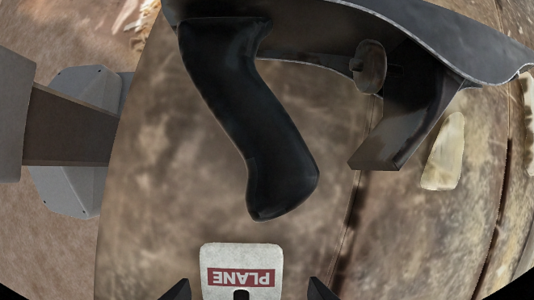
In the wrist view, the vertical jog that puts the tool tip in line with point column 455, row 131 is 3 inches up.
Point column 372, row 71 lies to the gripper's right.
The side of the gripper that point column 216, row 33 is on is the left.
In the wrist camera image, the vertical offset of point column 216, row 33 from the gripper's pointing line is 5 inches up.
From the wrist cam's viewpoint, getting the tool on point column 372, row 71 means going up.
The camera is separated from the lever cap by 5 inches.
Point column 455, row 131 lies to the gripper's right.
